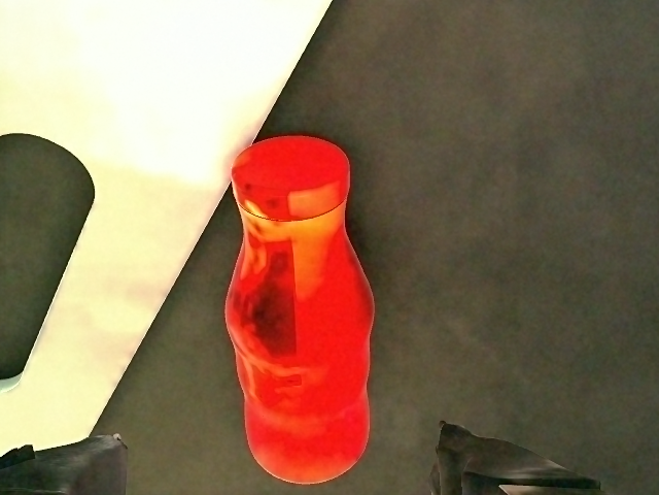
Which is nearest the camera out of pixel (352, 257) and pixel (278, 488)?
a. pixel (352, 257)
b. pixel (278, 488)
a. pixel (352, 257)
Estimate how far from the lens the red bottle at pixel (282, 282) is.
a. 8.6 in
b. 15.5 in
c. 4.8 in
c. 4.8 in
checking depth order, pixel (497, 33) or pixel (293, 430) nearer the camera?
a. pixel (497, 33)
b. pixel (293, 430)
a. pixel (497, 33)
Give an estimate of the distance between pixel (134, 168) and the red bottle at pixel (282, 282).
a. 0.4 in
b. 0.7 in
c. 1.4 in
c. 1.4 in
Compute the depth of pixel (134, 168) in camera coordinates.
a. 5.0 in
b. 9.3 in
a. 5.0 in
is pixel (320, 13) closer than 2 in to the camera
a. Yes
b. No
b. No
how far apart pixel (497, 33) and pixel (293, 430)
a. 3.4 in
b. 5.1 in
a. 3.4 in
